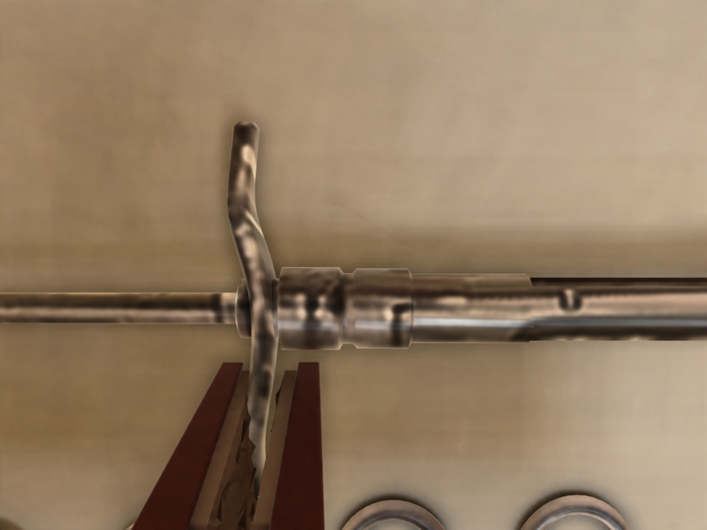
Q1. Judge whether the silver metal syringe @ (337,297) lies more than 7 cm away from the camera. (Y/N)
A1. Y

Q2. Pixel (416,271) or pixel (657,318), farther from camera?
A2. Pixel (416,271)

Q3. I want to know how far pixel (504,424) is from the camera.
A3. About 14.2 cm

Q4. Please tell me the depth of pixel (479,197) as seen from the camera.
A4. About 13.4 cm

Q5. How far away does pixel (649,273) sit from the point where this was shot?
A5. About 13.6 cm

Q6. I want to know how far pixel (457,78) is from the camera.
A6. About 12.9 cm

